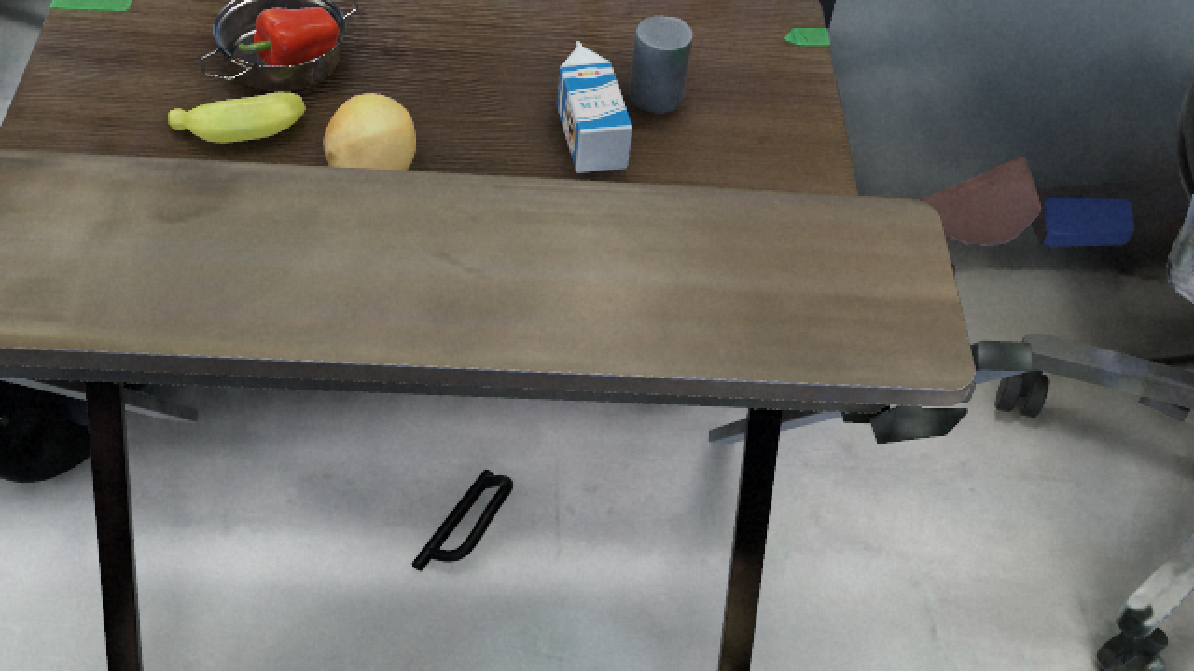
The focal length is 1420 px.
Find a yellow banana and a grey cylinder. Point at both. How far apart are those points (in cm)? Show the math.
Yellow banana: pixel (209, 125), depth ≈ 101.8 cm
Grey cylinder: pixel (668, 82), depth ≈ 107.6 cm
Offset in the image plane ≈ 33.4 cm
Depth offset = 107.6 - 101.8 = 5.8 cm
Straight-line distance = √(offset in the image plane² + depth offset²) = √(33.4² + 5.8²) = 33.9 cm
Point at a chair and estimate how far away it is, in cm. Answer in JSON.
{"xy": [1073, 355], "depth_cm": 176.7}
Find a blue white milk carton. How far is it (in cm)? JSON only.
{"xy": [594, 125], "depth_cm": 102.0}
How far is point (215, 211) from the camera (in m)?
0.806
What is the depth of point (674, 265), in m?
0.808
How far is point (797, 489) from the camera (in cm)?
174.6
